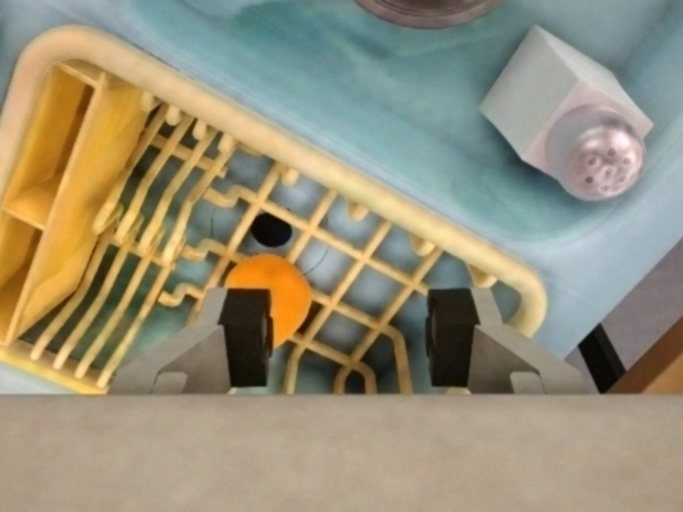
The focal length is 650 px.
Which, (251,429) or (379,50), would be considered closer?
(251,429)

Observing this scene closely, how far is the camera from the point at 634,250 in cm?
21.8

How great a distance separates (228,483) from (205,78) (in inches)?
5.28

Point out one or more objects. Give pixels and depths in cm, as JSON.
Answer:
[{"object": "white salt shaker", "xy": [546, 85], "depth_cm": 20.7}, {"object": "yellow dish rack", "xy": [24, 238], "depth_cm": 25.1}]

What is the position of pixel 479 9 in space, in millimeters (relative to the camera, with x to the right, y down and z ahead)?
(38, -67, 177)

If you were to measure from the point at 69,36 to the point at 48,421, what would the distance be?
0.118m

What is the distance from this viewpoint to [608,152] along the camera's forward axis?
178 mm

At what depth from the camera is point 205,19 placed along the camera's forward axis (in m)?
0.214

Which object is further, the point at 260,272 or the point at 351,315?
the point at 351,315

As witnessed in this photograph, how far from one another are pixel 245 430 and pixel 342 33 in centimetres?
17.4

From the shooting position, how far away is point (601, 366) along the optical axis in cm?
93.2

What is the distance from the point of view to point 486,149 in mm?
257

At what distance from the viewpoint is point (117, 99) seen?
201 mm

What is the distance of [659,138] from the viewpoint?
8.06 inches

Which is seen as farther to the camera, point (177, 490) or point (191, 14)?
point (191, 14)

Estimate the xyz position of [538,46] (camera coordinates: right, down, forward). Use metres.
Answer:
(0.068, -0.072, 0.223)

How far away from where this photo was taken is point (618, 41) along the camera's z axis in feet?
0.772

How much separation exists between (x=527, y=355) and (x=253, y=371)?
0.060 m
